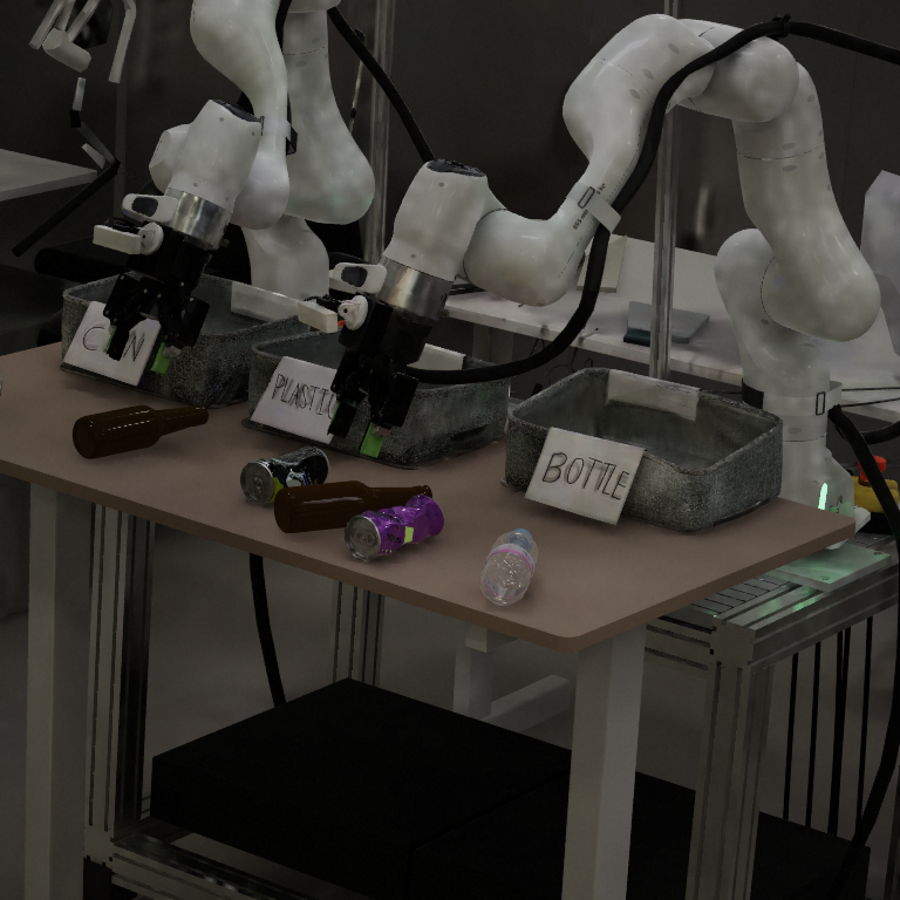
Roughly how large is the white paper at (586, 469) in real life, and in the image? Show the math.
Real size ~ 9.6 cm
Edge pixels: (573, 513), (596, 437)
Apparent size = sqrt((596 - 573)**2 + (513 - 437)**2) = 79 px
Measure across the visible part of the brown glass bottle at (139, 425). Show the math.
Real size ~ 5.3 cm
Edge pixels: (136, 405), (144, 447)
Apparent size = sqrt((144 - 136)**2 + (447 - 405)**2) = 43 px
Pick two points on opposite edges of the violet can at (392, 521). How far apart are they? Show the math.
Real size ~ 4.6 cm
Edge pixels: (388, 508), (400, 546)
Apparent size = sqrt((400 - 388)**2 + (546 - 508)**2) = 40 px
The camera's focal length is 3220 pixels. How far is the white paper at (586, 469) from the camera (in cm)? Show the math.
Depth = focal length * real size / apparent size = 3220 * 9.6 / 79 = 391.3 cm
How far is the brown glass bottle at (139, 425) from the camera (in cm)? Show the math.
Depth = focal length * real size / apparent size = 3220 * 5.3 / 43 = 396.9 cm
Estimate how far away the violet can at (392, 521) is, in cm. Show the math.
Depth = focal length * real size / apparent size = 3220 * 4.6 / 40 = 370.3 cm
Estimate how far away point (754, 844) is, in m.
4.06
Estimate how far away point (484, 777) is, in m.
4.67
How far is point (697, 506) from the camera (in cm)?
379.8
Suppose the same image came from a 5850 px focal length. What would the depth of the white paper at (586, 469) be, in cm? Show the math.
Depth = focal length * real size / apparent size = 5850 * 9.6 / 79 = 710.9 cm
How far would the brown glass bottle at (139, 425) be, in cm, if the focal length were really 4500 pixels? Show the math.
Depth = focal length * real size / apparent size = 4500 * 5.3 / 43 = 554.7 cm
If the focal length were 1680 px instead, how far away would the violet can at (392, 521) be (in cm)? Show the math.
Depth = focal length * real size / apparent size = 1680 * 4.6 / 40 = 193.2 cm
